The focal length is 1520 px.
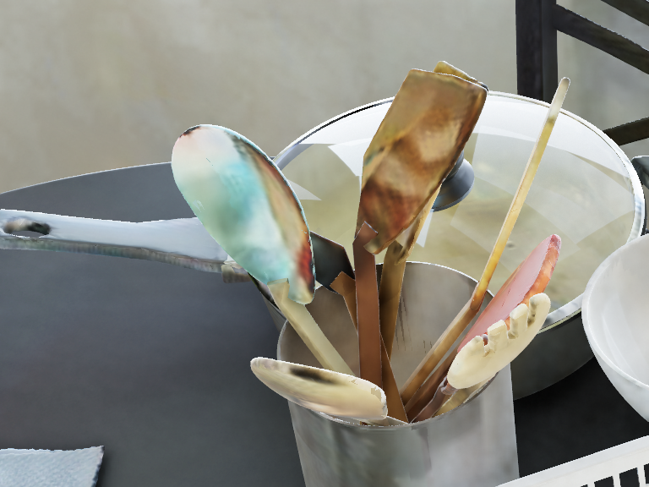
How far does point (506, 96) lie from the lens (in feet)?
3.653

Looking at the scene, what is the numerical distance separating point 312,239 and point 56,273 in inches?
14.05

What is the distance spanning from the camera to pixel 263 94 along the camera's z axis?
1715 millimetres

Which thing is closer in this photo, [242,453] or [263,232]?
[263,232]

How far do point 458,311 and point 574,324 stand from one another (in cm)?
9.6

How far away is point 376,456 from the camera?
803 millimetres

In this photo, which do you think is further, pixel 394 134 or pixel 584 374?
pixel 584 374

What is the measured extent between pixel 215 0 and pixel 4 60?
15.68 inches

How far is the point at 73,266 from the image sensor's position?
45.78 inches

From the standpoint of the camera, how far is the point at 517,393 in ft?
3.180

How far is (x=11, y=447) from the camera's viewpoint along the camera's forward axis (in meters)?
1.026

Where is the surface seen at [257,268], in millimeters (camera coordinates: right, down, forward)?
(-38, 14, 850)

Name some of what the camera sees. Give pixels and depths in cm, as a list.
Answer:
- gray frying pan [163,244]: 105.0 cm
- pale wooden spoon [335,393]: 70.2 cm
- turquoise-headed spoon [257,208]: 83.4 cm
- pale pasta fork [505,345]: 70.3 cm
- brown wooden spatula [444,108]: 82.9 cm

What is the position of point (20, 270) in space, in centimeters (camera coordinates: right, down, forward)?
(-23.4, 2.1, 116.8)

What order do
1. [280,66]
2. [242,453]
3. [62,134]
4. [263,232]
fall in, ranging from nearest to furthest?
1. [263,232]
2. [242,453]
3. [280,66]
4. [62,134]

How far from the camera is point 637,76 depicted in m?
1.424

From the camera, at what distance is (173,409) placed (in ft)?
3.386

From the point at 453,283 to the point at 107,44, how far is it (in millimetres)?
1020
